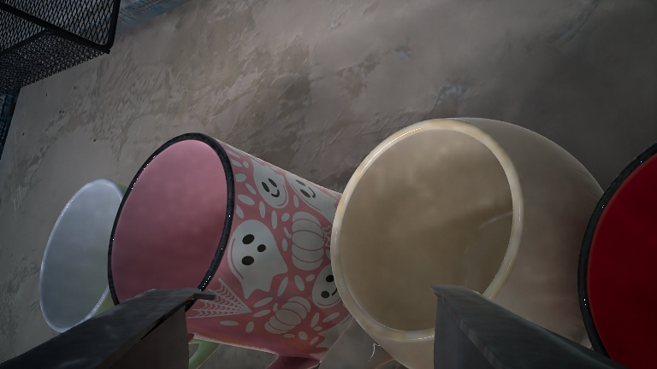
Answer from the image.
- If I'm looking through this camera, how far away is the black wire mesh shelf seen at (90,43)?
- 47.5 cm
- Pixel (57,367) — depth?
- 6.1 cm
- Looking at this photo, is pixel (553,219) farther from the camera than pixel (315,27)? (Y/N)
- N
